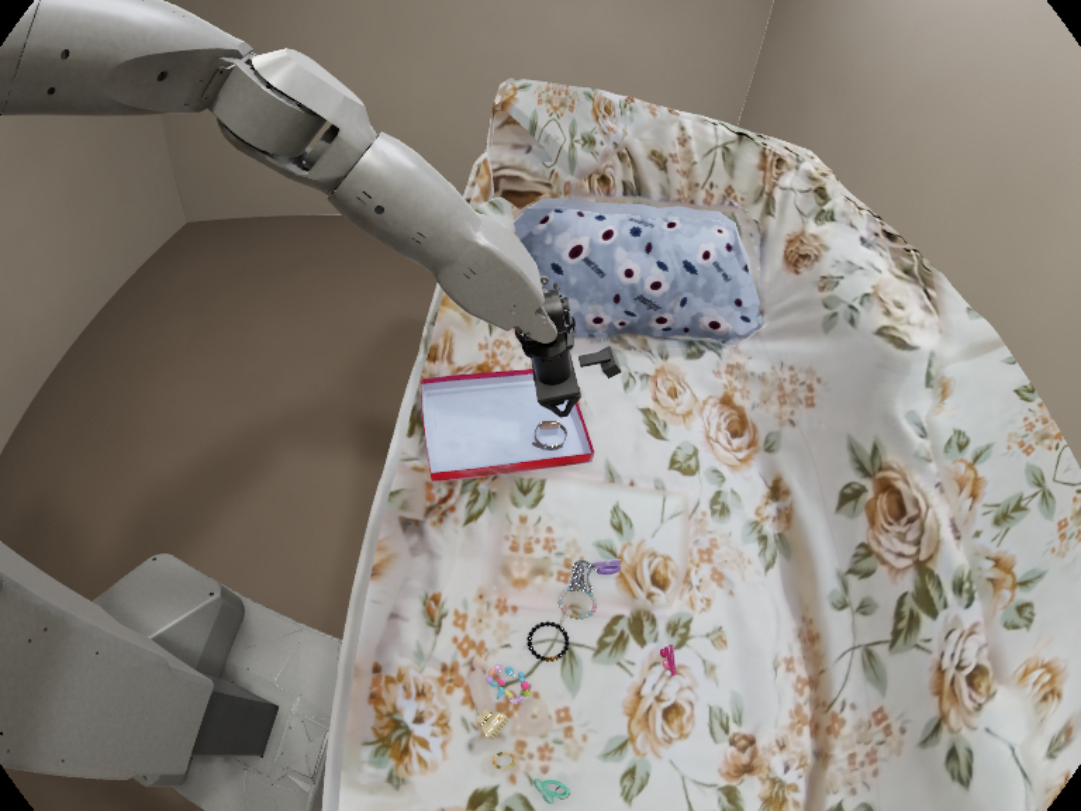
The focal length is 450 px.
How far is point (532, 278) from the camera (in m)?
0.526
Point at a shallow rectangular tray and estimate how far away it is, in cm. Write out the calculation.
Location: (476, 410)
Edges: (424, 431), (581, 412)
Span in pixels = √((581 − 424)² + (431 − 412)²) = 158 px
True span ≈ 30.0 cm
Distance = focal length × true span / span in pixels = 450 × 30.0 / 158 = 85.4 cm
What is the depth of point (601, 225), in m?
0.927
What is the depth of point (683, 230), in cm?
92.0
